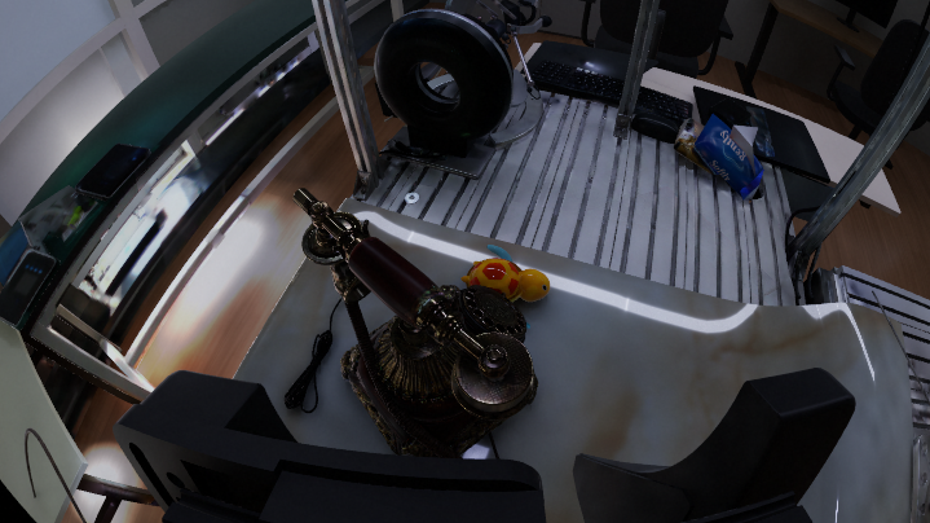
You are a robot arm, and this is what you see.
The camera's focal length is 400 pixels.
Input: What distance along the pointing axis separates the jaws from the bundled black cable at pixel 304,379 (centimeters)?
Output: 26.6 centimeters.
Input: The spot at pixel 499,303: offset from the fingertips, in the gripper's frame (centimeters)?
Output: Right 0.9 centimeters, down 7.2 centimeters, forward 29.0 centimeters.
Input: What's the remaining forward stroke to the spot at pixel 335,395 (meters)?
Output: 0.264 meters.
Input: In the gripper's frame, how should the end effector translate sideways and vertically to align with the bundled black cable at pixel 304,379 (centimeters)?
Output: Left 23.6 centimeters, down 17.6 centimeters.
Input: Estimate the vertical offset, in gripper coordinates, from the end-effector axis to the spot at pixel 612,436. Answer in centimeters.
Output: Down 22.0 centimeters.
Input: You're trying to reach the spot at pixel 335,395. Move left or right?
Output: Left.
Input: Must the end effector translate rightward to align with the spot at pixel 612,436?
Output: Yes.
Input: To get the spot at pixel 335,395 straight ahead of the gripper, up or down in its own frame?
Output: Down.
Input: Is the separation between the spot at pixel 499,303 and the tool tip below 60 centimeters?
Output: Yes.
